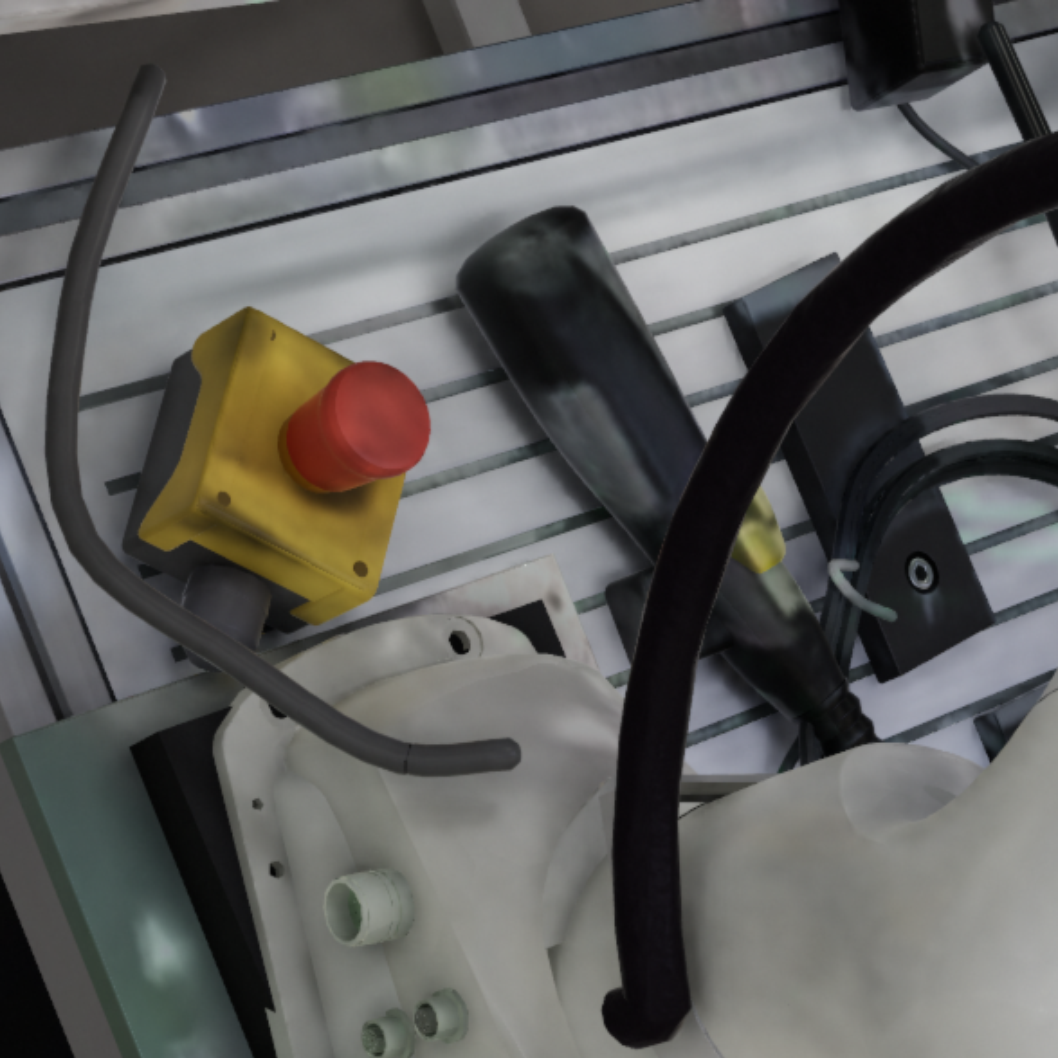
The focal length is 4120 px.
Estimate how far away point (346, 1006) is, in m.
1.334
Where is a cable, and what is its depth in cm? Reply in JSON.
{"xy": [101, 563], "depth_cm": 128.7}
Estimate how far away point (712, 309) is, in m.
1.571
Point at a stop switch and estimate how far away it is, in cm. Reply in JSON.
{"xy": [273, 404], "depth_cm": 135.4}
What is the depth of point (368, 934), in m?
1.301
